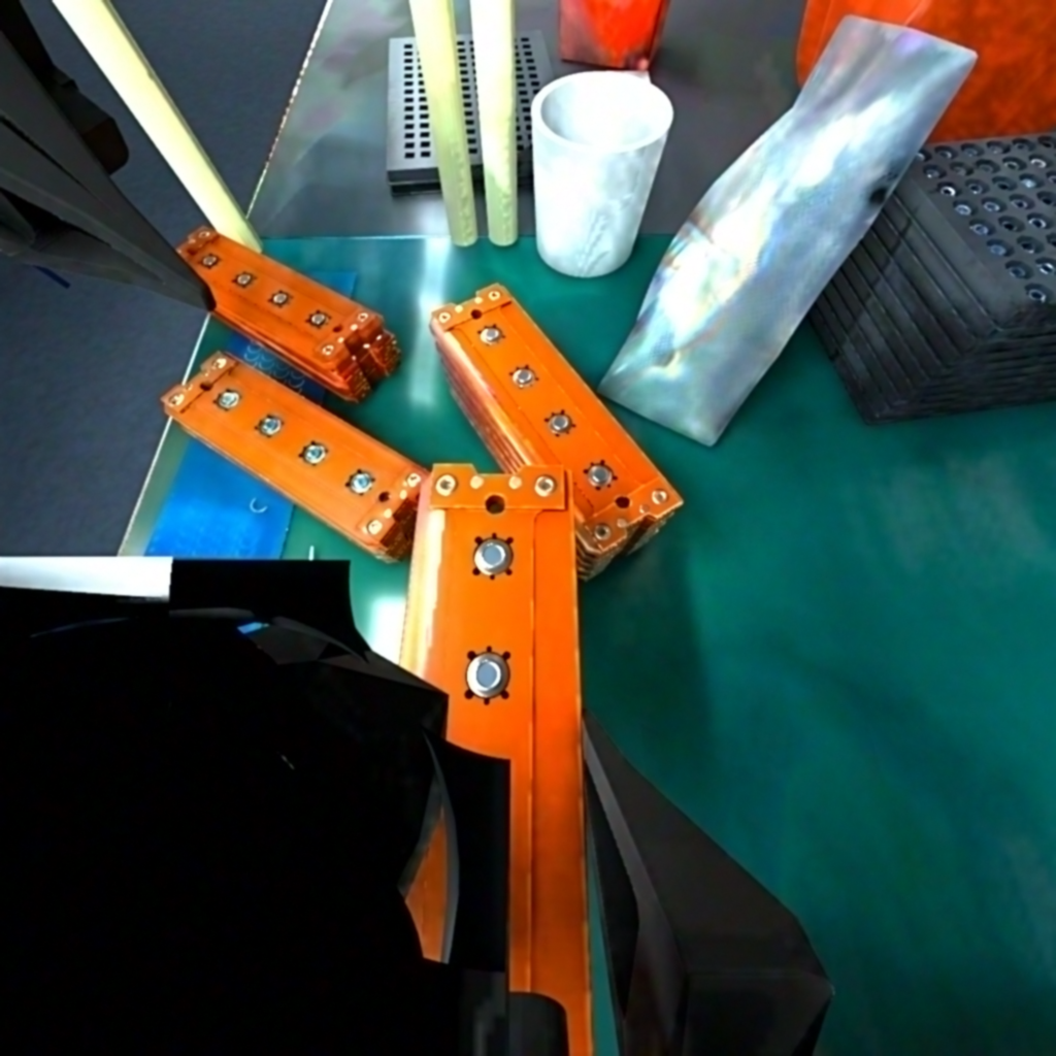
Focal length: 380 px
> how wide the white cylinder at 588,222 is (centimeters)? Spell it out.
ten centimetres
